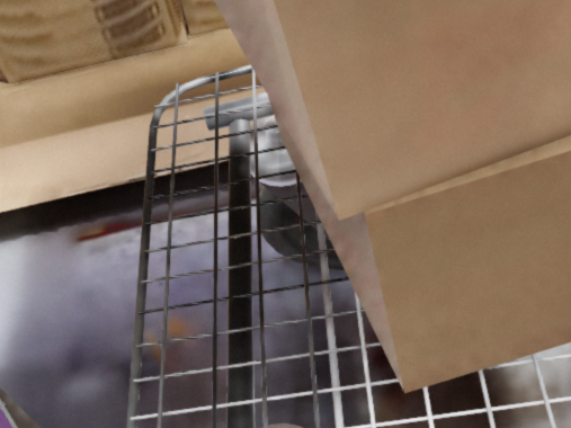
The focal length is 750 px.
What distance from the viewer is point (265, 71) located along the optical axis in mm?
376

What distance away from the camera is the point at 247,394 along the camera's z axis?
597 mm

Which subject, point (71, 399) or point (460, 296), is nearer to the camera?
point (460, 296)

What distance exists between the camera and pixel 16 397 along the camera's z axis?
3.040ft

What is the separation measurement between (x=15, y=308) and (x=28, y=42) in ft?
1.207

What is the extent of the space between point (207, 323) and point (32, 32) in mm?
472

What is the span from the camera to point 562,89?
334 mm

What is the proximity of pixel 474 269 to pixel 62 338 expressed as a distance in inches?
26.93

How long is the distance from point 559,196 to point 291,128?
14.3cm

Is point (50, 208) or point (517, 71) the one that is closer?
point (517, 71)

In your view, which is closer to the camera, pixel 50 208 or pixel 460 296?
pixel 460 296

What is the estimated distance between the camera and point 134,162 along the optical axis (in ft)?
3.315

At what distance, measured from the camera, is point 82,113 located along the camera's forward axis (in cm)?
105.0

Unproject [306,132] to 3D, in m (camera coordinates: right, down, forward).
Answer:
(0.009, -0.036, 0.328)

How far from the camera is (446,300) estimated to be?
1.456 feet

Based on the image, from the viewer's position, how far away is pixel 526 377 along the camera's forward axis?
86.7 centimetres

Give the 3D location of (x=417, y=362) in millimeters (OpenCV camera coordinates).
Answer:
(88, 99, 499)

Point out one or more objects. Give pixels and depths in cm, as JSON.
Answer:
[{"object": "wire shopping cart", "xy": [273, 163], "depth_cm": 78.4}]
